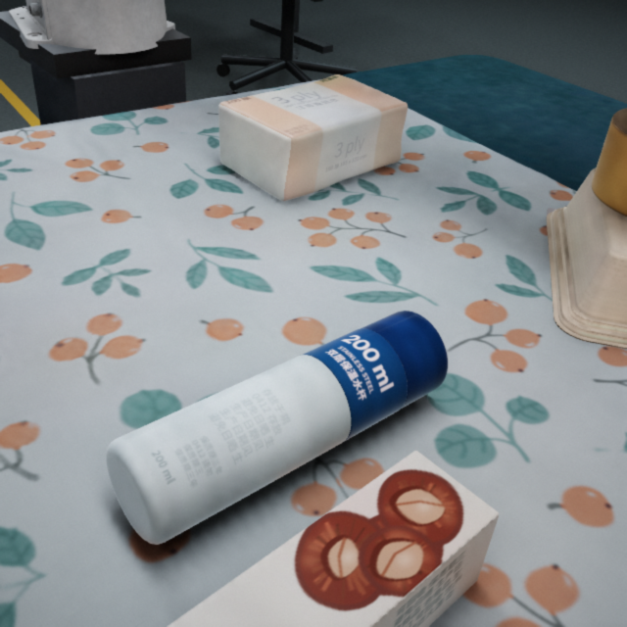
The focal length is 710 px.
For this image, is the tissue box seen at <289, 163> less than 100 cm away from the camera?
Yes

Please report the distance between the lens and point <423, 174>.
It's about 63.6 cm away.

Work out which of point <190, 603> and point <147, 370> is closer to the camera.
Point <190, 603> sits closer.

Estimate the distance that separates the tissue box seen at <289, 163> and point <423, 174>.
My estimate is 14.5 cm.

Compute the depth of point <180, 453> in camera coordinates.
The camera is 28.7 cm from point <180, 453>.

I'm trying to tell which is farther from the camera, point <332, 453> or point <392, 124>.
The more distant is point <392, 124>.

